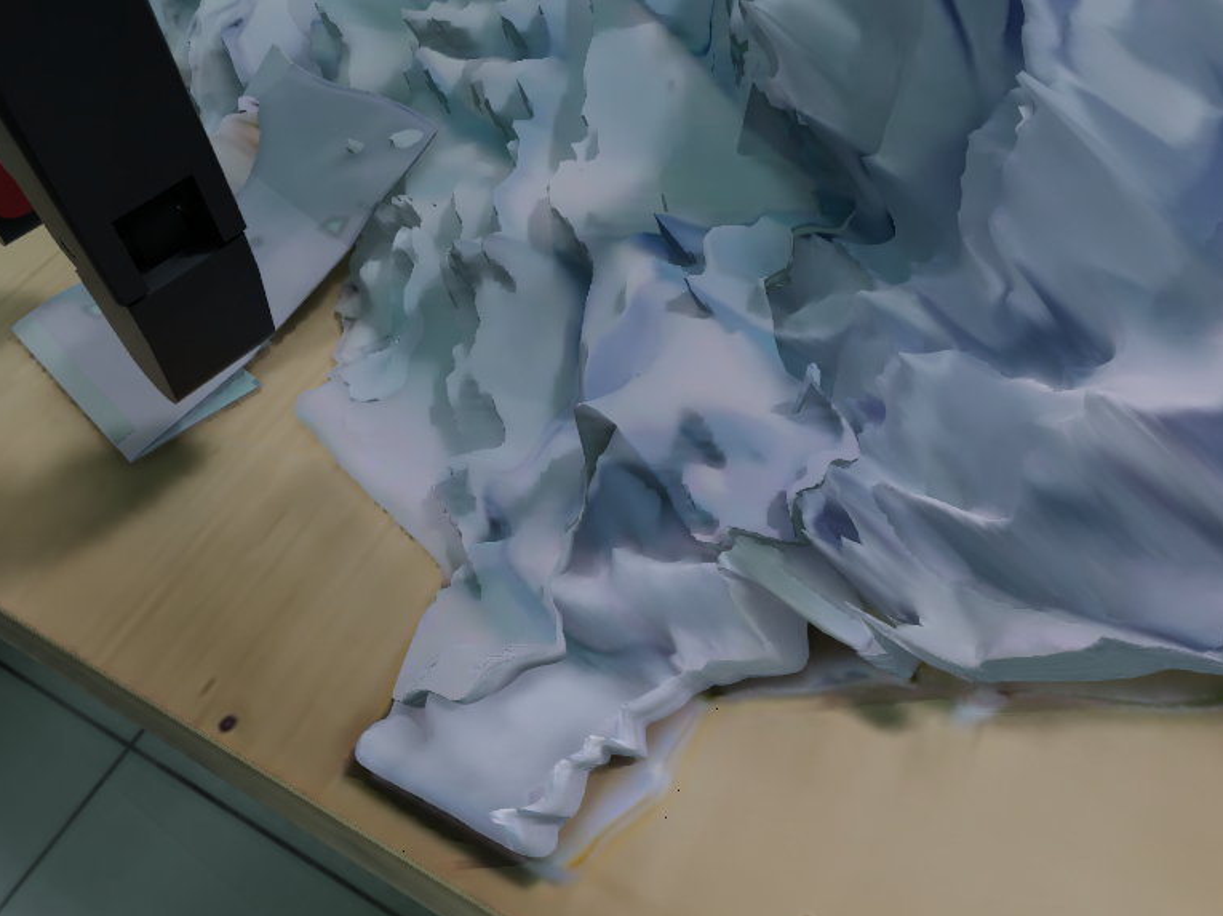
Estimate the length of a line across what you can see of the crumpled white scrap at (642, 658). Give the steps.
Actual span ~ 10.5 cm
Endpoints: (492, 840), (744, 536)
Apparent span = sqrt((744 - 492)**2 + (840 - 536)**2) = 395 px
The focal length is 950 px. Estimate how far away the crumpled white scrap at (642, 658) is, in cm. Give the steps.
Distance from the camera = focal length * actual span / apparent span = 950 * 10.5 / 395 = 25.3 cm
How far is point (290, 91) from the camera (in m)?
0.391
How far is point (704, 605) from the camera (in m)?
0.260
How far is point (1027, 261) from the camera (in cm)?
24.0
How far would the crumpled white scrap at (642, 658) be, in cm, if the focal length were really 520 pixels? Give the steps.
Distance from the camera = focal length * actual span / apparent span = 520 * 10.5 / 395 = 13.8 cm
